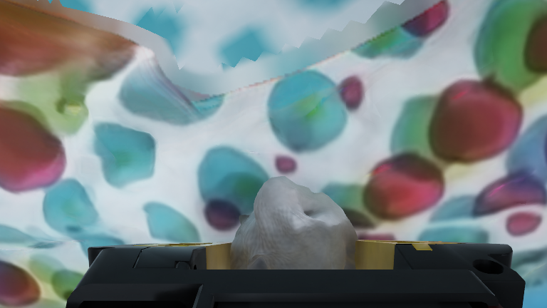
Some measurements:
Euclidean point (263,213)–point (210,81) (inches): 1.8
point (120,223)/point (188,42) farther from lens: point (120,223)
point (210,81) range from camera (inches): 5.8
